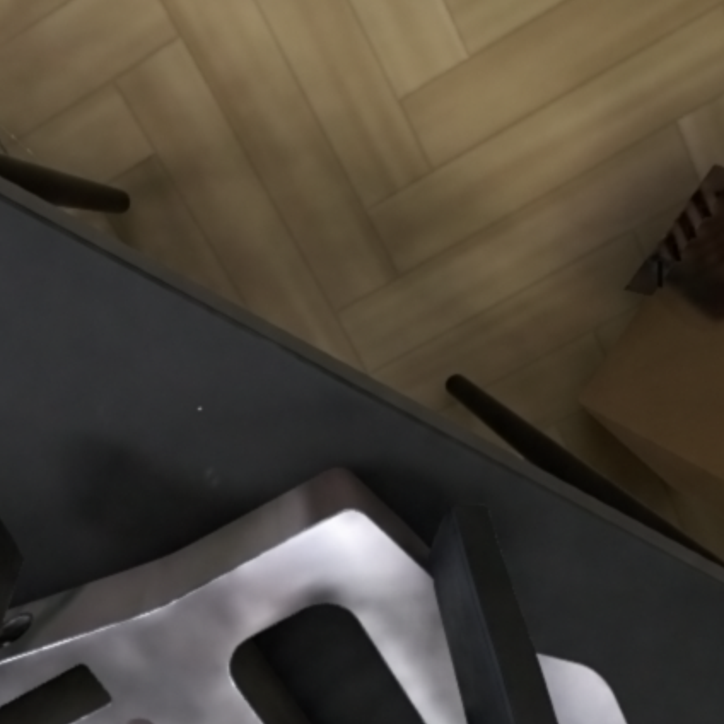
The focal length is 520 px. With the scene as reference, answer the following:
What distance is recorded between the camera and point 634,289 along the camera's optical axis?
953 mm

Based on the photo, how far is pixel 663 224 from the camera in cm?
94.5

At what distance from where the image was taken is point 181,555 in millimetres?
118

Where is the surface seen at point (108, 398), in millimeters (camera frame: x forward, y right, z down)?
(109, -61, 8)

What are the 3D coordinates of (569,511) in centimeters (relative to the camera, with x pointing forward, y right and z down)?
(14.1, 4.4, 3.5)

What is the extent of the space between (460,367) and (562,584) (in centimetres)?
79.5

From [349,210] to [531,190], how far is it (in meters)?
0.290

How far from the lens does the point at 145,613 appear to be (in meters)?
0.103

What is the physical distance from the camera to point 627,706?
0.524ft

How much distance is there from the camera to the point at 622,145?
89.8 cm

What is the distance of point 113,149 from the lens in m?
0.724

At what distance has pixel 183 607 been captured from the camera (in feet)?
0.342

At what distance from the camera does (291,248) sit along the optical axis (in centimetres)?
82.2

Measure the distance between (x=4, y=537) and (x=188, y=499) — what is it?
0.040m

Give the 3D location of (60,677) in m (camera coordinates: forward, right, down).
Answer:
(0.122, -0.080, 0.079)
